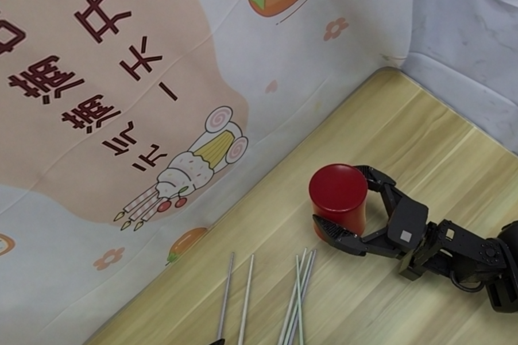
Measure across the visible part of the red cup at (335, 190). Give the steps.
Physical span ≈ 9.2 cm
Endpoints: (310, 179), (365, 205)
Span in the image = √((365 - 310)² + (205 - 179)²) = 61 px
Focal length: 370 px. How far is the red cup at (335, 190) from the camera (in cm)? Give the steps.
Distance = focal length · physical span / span in the image = 370 · 9.2 / 61 = 55.8 cm
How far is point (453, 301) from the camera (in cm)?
69.6
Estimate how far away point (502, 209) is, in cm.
73.6
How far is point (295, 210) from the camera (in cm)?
79.7
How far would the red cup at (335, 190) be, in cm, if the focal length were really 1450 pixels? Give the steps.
Distance = focal length · physical span / span in the image = 1450 · 9.2 / 61 = 218.7 cm
